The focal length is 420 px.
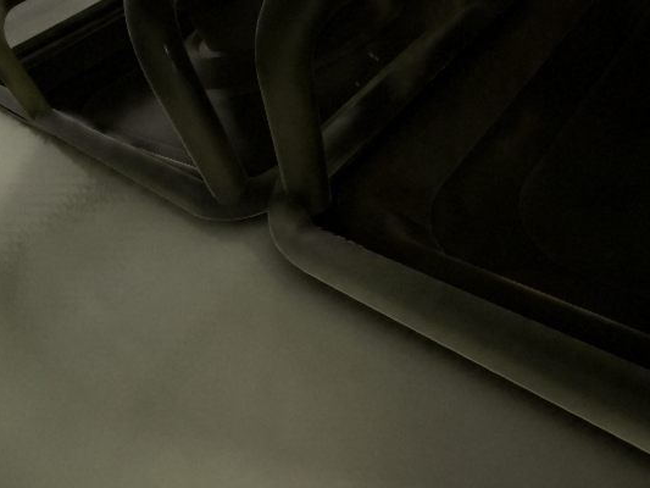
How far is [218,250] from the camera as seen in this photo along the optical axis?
0.249ft

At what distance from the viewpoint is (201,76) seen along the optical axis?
0.175 m

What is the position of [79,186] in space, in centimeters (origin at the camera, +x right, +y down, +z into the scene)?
(-6.2, -1.5, 10.9)

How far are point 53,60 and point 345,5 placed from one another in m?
0.148

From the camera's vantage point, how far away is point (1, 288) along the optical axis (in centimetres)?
8.3

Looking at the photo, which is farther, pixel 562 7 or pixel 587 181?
pixel 562 7

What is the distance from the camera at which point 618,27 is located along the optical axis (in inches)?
4.33

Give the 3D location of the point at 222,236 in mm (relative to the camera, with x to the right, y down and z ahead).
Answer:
(-19, -1, 78)

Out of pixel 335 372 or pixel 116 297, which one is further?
pixel 116 297

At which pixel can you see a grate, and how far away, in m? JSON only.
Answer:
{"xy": [514, 354], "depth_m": 0.040}

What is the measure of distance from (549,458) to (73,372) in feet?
0.210

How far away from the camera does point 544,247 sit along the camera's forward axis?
3.00 inches

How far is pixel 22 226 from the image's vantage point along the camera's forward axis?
0.104 meters

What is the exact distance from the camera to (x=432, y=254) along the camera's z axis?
61 millimetres

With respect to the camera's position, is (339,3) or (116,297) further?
(116,297)

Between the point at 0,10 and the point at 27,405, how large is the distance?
118 millimetres

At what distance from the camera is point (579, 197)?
0.081 m

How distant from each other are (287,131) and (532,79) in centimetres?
7.6
